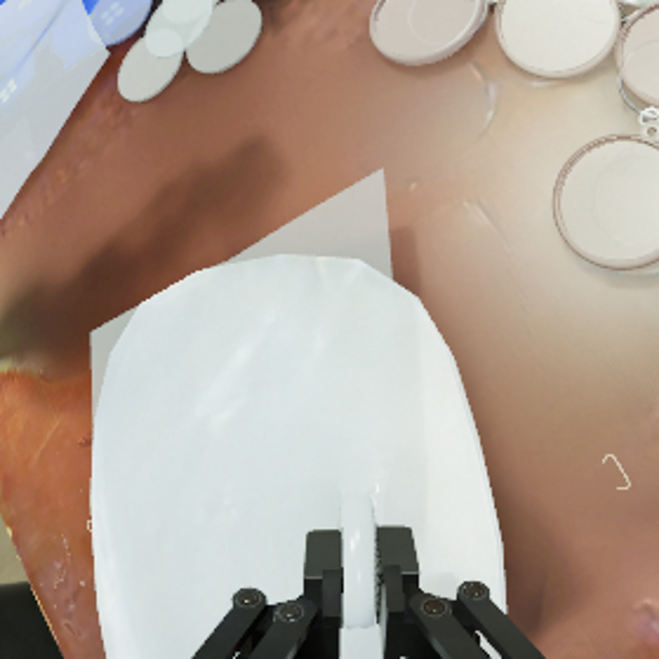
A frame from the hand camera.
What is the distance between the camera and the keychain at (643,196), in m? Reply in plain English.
The depth of the keychain at (643,196) is 0.186m.
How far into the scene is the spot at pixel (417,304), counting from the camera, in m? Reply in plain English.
The distance between the lens and the spot at pixel (417,304) is 0.211m.
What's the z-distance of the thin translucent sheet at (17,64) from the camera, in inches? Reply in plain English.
The thin translucent sheet at (17,64) sits 13.4in from the camera.
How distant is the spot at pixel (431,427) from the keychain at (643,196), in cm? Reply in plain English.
The estimated distance from the spot at pixel (431,427) to the keychain at (643,196) is 9.0cm.
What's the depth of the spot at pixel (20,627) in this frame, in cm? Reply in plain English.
The depth of the spot at pixel (20,627) is 47.2cm.
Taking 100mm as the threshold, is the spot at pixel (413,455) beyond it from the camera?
yes
